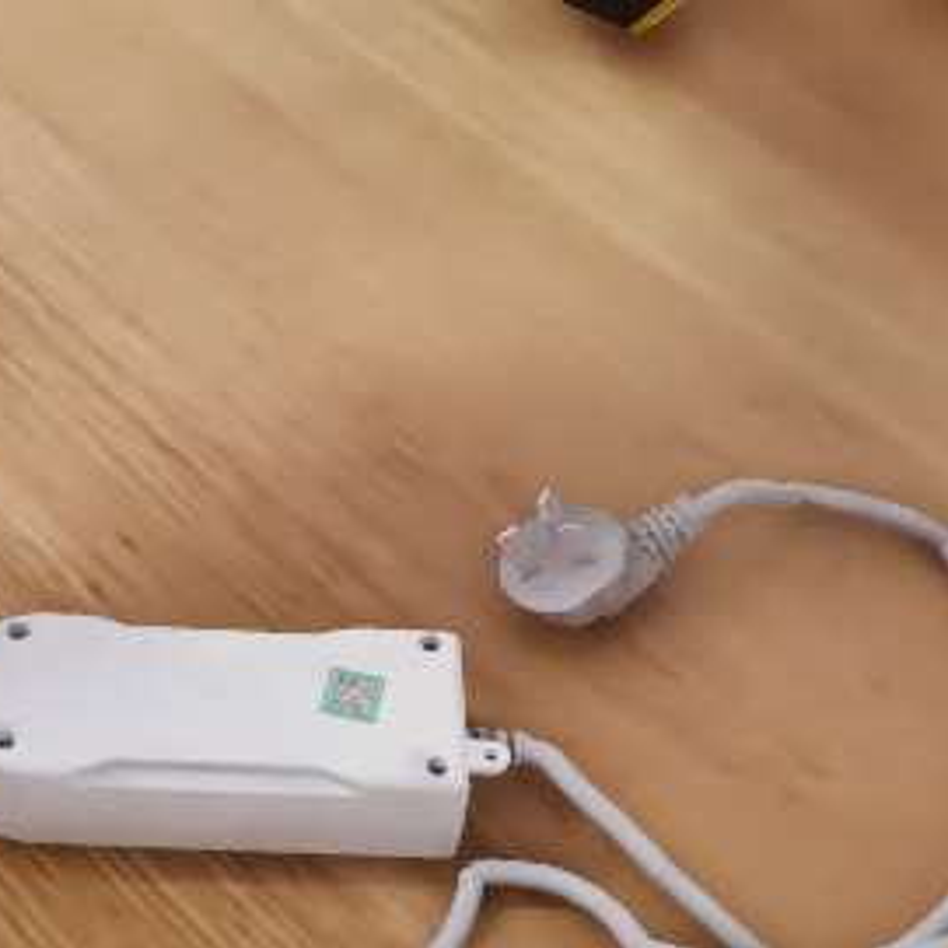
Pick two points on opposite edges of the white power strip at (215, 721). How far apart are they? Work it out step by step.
Real size ~ 5.6 cm
Opposite edges: (209, 849), (220, 629)
Apparent size = sqrt((220 - 209)**2 + (849 - 629)**2) = 220 px
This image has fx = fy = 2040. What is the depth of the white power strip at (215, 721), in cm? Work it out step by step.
Distance from the camera = focal length * real size / apparent size = 2040 * 5.6 / 220 = 51.9 cm
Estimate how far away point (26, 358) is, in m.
0.631
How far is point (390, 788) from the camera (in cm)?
49.5
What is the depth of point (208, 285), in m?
0.665
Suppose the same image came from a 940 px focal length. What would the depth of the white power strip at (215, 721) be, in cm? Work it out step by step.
Distance from the camera = focal length * real size / apparent size = 940 * 5.6 / 220 = 23.9 cm
